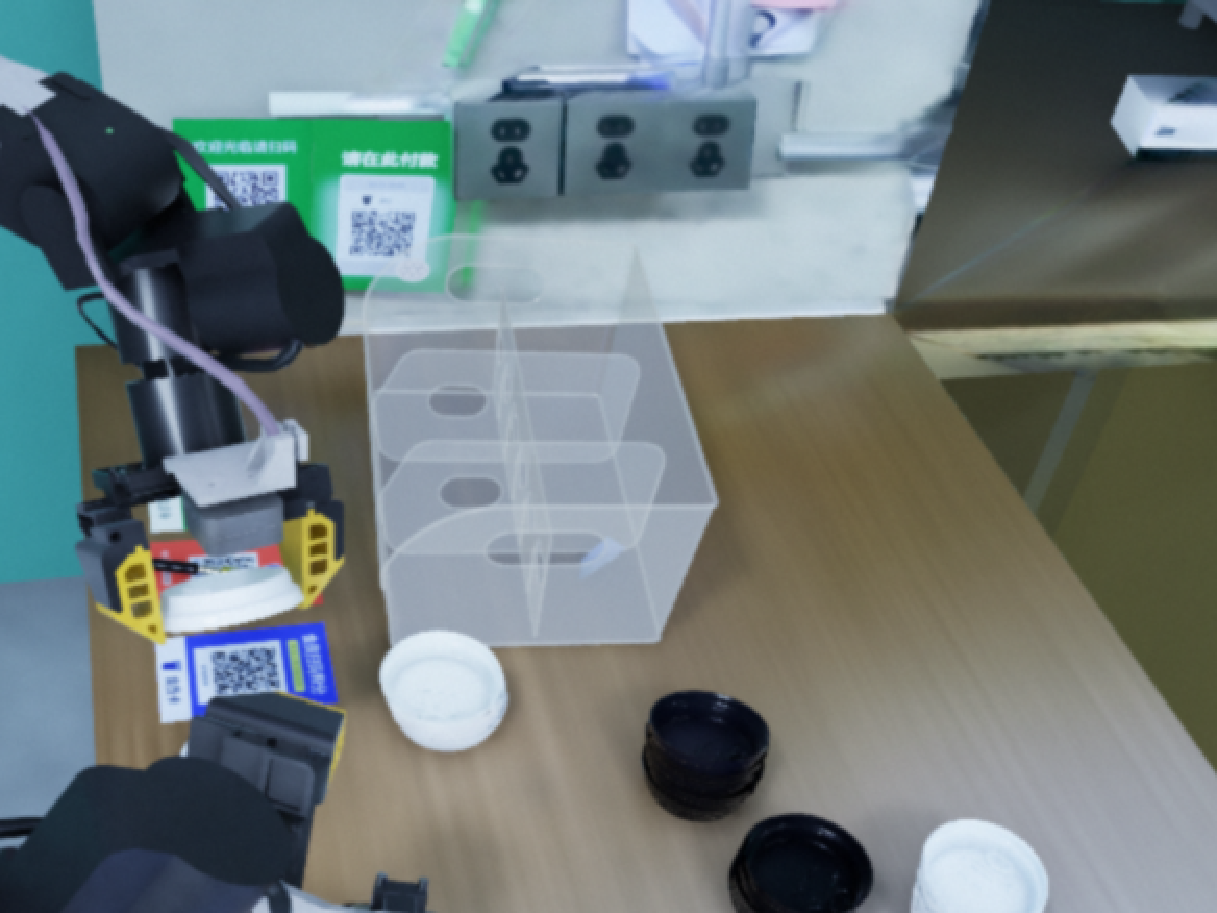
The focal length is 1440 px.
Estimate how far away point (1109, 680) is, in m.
1.155
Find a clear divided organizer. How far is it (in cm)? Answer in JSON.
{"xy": [549, 472], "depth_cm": 109.0}
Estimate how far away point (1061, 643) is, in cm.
117.8
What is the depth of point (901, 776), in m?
1.045
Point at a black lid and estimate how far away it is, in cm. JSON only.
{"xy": [705, 745], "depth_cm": 97.3}
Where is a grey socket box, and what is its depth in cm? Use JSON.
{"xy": [586, 159], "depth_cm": 121.9}
